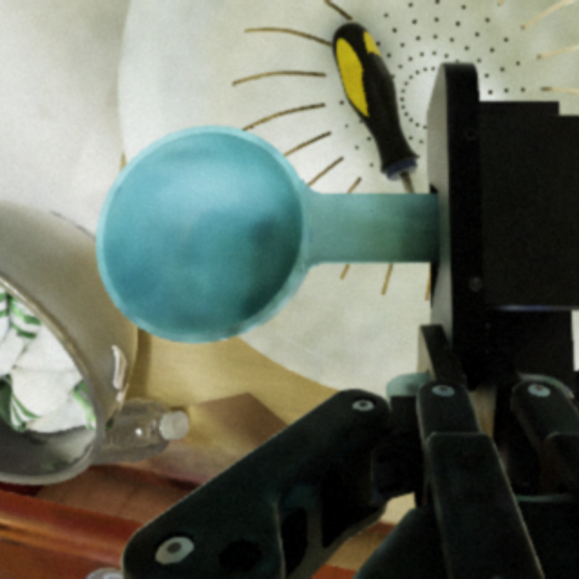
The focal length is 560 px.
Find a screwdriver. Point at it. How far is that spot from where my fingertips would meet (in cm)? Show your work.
Where the fingertips would meet: pixel (453, 354), depth ≈ 16.9 cm
Screwdriver: pixel (395, 152), depth ≈ 31.8 cm
Forward = object depth - fingertip depth = 31.8 - 16.9 = 14.9 cm
Right of the fingertips ≈ -1.0 cm
Down from the fingertips ≈ -9.8 cm
Total distance = √(forward² + right² + down²) = √(14.9² + (-1.0)² + (-9.8)²) = 17.9 cm
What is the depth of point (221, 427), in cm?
59.9
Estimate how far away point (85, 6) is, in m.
0.388
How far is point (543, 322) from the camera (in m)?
0.181
